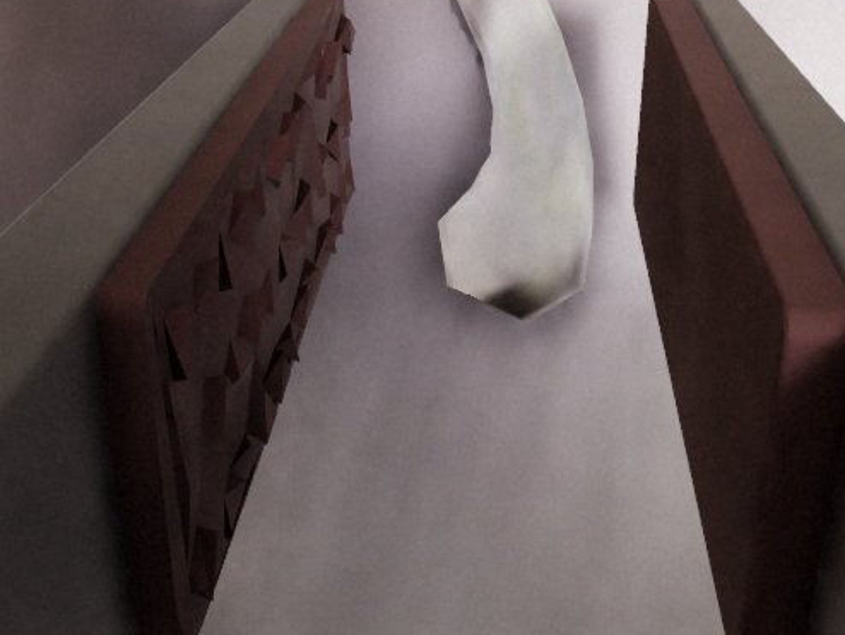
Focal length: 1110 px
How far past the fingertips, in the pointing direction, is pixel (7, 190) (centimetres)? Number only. 1.9
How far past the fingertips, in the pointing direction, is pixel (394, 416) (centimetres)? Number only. 1.0
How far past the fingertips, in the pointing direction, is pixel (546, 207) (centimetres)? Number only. 1.4
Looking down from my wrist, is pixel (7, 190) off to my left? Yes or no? yes
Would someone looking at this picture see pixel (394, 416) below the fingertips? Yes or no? yes
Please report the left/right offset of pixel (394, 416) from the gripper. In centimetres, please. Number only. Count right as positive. -1.2
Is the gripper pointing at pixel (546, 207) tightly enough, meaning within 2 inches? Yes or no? yes
